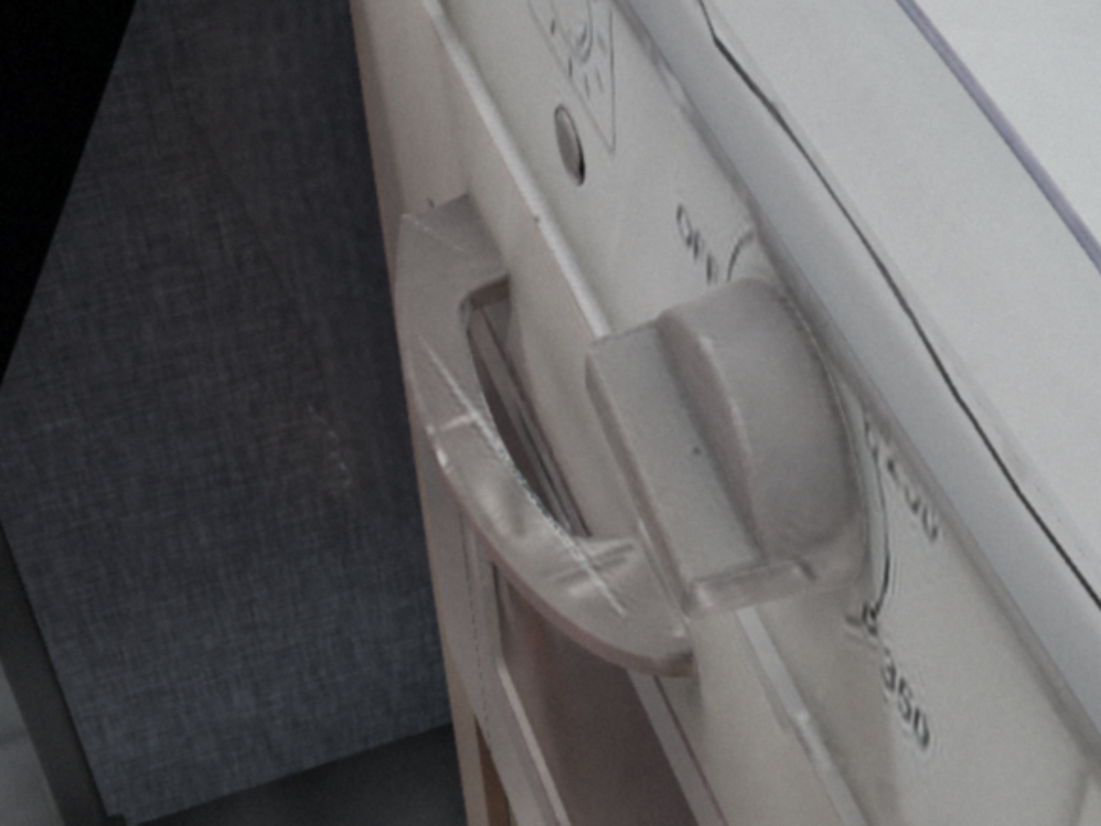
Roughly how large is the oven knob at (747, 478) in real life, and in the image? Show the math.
Actual size ≈ 4.0 cm
Opposite edges: (674, 304), (798, 596)
Size in pixels = √((798 - 674)² + (596 - 304)²) = 317 px
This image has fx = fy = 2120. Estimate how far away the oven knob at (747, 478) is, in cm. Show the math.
Distance = focal length × actual size / size in pixels = 2120 × 4.0 / 317 = 26.8 cm
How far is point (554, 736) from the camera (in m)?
0.55
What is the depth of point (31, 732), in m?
0.83
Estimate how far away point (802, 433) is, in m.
0.26
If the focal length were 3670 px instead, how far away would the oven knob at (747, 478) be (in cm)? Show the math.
Distance = focal length × actual size / size in pixels = 3670 × 4.0 / 317 = 46.3 cm
